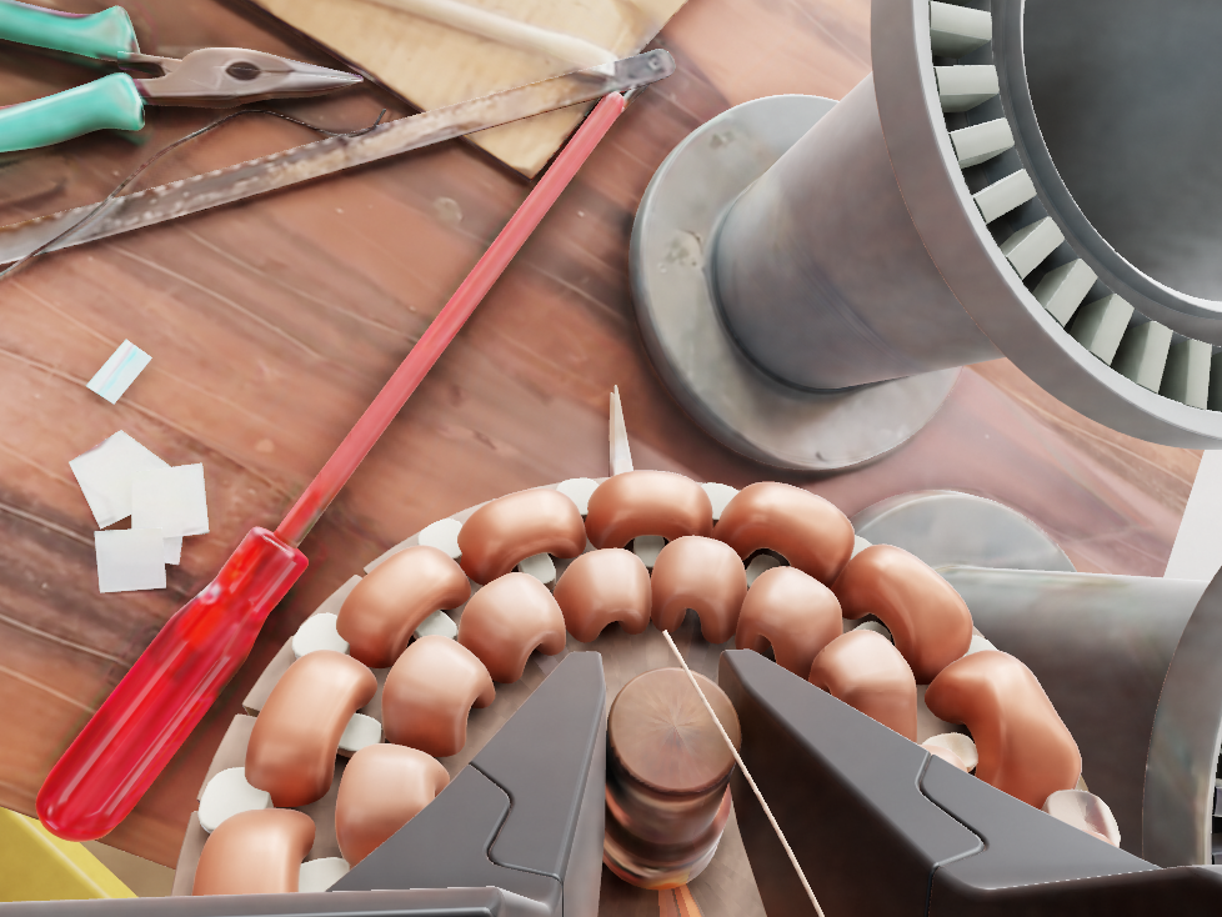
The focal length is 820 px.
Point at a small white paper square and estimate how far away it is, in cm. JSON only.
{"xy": [116, 560], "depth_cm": 26.0}
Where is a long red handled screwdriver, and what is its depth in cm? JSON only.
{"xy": [94, 783], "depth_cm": 23.6}
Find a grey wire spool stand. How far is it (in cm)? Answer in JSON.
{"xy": [1037, 174], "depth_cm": 16.1}
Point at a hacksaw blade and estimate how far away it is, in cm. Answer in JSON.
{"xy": [415, 135], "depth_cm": 29.4}
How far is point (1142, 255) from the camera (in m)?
0.230
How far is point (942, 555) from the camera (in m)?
0.334
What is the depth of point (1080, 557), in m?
0.367
